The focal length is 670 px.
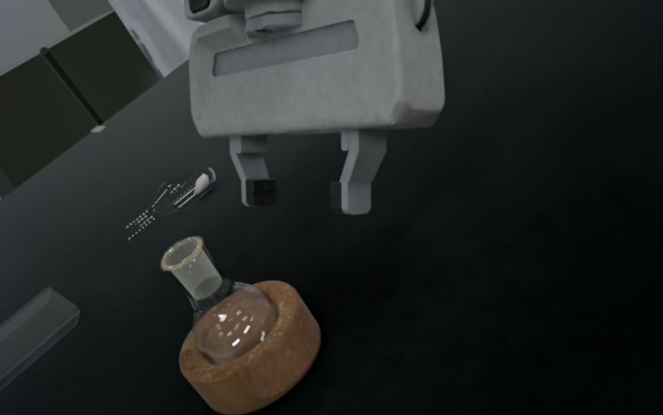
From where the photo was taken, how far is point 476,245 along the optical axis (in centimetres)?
39.2

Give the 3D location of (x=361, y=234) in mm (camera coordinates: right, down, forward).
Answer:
(21, 19, 465)

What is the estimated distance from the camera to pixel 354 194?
1.199 ft

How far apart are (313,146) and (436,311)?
0.308 meters

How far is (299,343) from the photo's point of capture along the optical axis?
367mm

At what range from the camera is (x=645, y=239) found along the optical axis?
0.330m

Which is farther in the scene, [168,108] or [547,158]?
[168,108]

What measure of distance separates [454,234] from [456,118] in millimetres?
158

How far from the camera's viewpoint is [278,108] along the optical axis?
1.279ft

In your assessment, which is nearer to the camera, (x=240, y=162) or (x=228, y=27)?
(x=228, y=27)

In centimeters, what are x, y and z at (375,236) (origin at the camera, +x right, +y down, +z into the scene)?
(3.0, 2.0, 45.4)

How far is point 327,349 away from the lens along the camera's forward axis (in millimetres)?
381

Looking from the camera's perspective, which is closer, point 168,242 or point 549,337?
point 549,337

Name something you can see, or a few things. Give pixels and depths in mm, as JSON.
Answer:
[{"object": "brown cork ring", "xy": [279, 349], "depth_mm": 357}, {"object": "clear narrow-necked vessel", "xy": [189, 183], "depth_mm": 650}]

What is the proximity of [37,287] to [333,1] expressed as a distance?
0.493 metres

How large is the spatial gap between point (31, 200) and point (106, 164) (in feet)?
0.468

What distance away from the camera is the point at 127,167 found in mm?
893

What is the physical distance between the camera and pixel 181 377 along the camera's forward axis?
0.429 m
